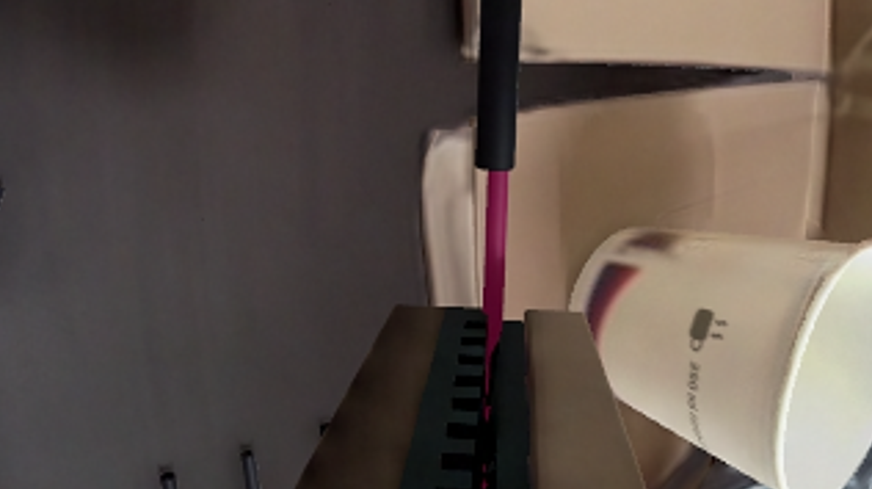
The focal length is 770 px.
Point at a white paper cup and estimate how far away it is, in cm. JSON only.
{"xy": [751, 335], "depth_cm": 18.1}
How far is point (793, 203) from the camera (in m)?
0.314
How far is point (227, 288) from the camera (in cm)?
16.2
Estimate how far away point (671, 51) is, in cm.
23.2
